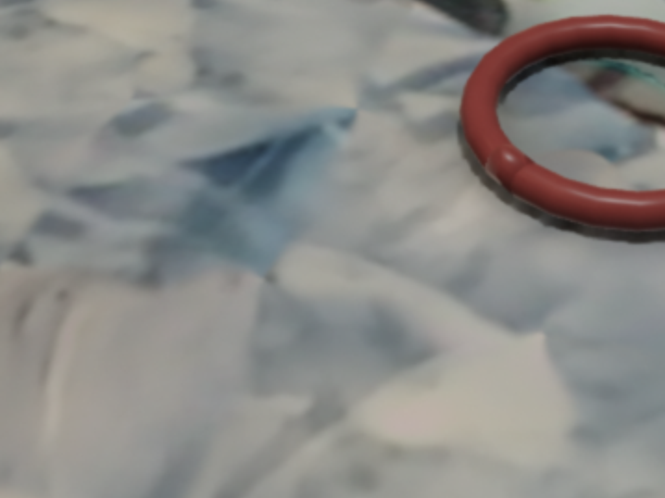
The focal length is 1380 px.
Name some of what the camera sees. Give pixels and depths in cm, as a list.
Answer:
- red ring [588, 36]: 30.5 cm

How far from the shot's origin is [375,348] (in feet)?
0.813

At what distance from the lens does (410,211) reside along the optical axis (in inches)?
10.78

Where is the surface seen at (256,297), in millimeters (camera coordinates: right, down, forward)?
(-14, 9, 258)

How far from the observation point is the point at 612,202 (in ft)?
0.861

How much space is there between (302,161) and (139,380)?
6.4cm

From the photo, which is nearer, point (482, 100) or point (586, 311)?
point (586, 311)

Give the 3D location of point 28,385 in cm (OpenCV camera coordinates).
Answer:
(-5.2, 2.4, 24.4)

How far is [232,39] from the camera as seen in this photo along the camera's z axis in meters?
0.318

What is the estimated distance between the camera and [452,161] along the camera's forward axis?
28.4 centimetres

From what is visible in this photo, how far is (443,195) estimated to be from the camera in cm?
27.7

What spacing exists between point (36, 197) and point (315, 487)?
3.62 inches

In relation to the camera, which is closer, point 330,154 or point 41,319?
point 41,319

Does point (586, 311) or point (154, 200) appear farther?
point (154, 200)

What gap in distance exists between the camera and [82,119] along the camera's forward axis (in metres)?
0.298

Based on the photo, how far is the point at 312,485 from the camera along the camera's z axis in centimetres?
22.7
